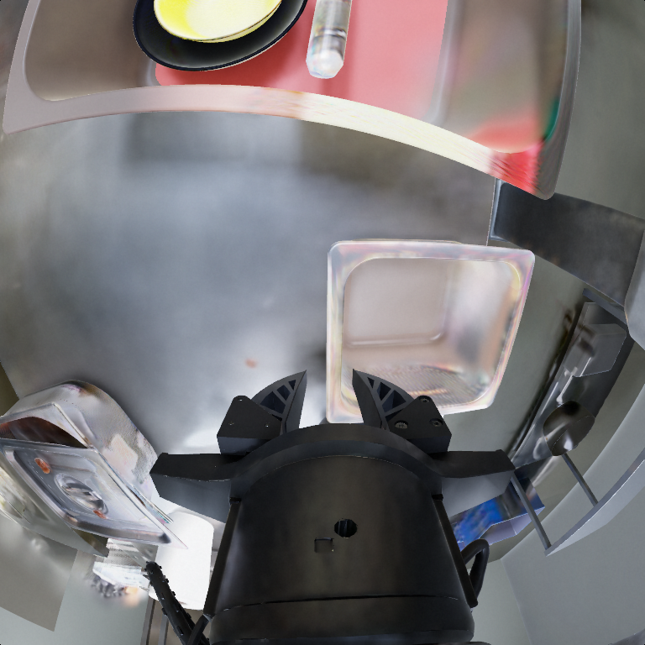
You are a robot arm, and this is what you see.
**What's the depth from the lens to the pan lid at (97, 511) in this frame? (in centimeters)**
37.5 cm

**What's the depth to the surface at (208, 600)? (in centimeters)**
5.6 cm

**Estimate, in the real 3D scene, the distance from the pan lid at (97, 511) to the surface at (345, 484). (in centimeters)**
57.3 cm

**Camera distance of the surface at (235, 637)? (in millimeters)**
38 mm

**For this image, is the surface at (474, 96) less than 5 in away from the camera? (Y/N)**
N

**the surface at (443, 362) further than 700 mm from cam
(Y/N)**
N

